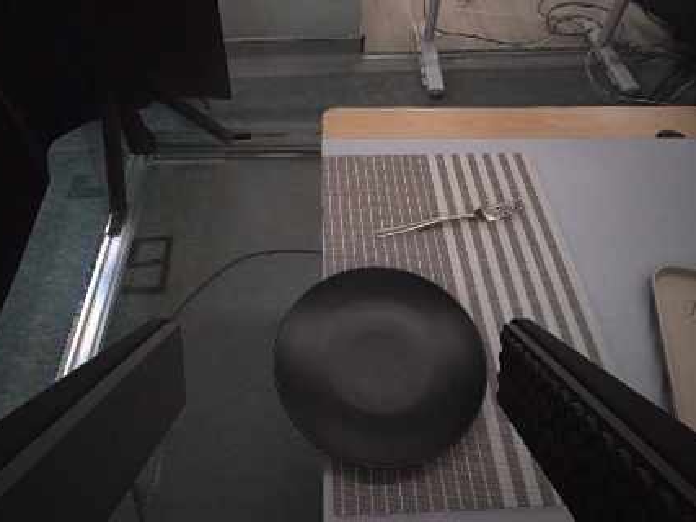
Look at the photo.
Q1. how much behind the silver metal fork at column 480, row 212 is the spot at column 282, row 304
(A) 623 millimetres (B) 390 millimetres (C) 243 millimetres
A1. A

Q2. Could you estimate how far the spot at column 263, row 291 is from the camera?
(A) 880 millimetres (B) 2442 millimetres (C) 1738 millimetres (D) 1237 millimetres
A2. D

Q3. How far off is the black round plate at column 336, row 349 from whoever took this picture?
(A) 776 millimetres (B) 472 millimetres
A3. B

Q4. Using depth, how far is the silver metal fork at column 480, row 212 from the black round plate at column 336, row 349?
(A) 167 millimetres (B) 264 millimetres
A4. B

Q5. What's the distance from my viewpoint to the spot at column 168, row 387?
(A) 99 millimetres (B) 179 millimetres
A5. A

